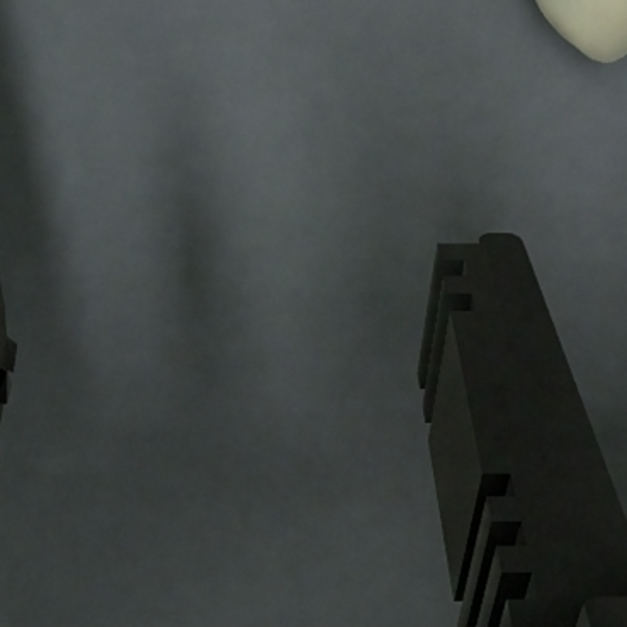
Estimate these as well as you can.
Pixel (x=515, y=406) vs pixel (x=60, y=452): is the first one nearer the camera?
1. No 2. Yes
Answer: 2. Yes
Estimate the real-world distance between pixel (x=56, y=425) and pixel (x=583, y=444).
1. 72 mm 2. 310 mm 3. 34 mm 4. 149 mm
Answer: 4. 149 mm
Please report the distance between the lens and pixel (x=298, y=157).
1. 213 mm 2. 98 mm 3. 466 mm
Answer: 1. 213 mm
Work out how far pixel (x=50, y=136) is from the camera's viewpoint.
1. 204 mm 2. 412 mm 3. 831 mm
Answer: 1. 204 mm
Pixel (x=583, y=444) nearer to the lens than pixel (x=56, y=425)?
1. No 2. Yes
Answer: 2. Yes
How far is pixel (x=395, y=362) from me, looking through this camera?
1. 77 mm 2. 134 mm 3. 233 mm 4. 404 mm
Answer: 3. 233 mm
